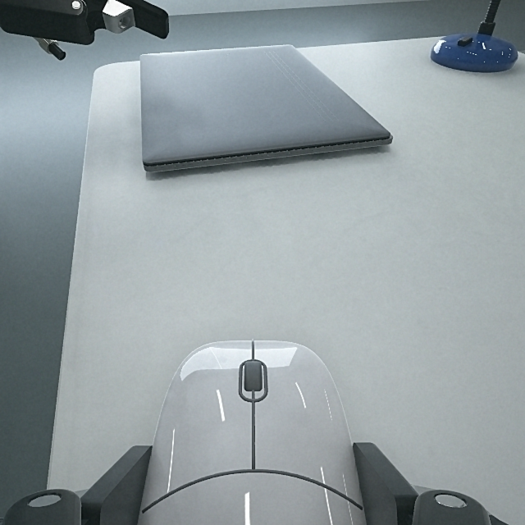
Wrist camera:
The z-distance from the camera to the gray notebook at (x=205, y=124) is 34.5 centimeters.
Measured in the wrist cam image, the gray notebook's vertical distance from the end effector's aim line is 21.5 centimeters up.
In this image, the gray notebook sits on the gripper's left.
